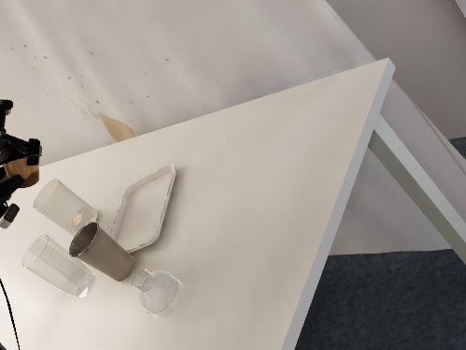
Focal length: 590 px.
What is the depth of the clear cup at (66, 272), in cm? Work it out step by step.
True size ~ 17.0 cm
Opposite edges: (29, 246), (91, 290)
Size in the image = sqrt((91 - 29)**2 + (290 - 246)**2) = 76 px
Distance from the camera = focal length * true size / size in the image = 590 * 17.0 / 76 = 132.0 cm
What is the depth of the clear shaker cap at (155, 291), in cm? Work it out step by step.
True size ~ 9.5 cm
Opposite edges: (132, 280), (179, 303)
Size in the image = sqrt((179 - 132)**2 + (303 - 280)**2) = 52 px
Distance from the camera = focal length * true size / size in the image = 590 * 9.5 / 52 = 107.8 cm
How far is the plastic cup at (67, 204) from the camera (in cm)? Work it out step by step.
True size ~ 9.2 cm
Opposite edges: (54, 222), (76, 194)
Size in the image = sqrt((76 - 54)**2 + (222 - 194)**2) = 36 px
Distance from the camera = focal length * true size / size in the image = 590 * 9.2 / 36 = 150.8 cm
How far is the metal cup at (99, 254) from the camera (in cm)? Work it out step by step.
True size ~ 14.2 cm
Opposite edges: (77, 232), (124, 279)
Size in the image = sqrt((124 - 77)**2 + (279 - 232)**2) = 66 px
Distance from the camera = focal length * true size / size in the image = 590 * 14.2 / 66 = 126.9 cm
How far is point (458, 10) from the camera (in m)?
1.471
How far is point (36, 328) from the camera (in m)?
1.415
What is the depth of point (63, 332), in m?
1.314
